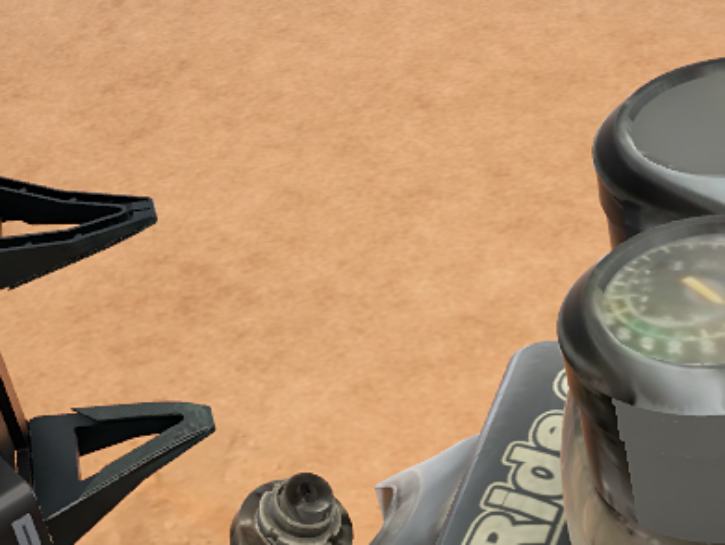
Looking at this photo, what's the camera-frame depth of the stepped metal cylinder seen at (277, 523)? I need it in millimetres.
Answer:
872
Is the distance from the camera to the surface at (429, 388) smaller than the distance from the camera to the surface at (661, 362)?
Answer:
No
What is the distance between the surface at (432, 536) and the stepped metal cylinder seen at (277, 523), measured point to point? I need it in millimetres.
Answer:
89
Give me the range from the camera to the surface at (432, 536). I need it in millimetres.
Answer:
821
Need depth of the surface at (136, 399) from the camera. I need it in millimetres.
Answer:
2519
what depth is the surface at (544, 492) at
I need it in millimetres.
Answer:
786
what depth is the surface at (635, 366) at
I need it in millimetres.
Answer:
566
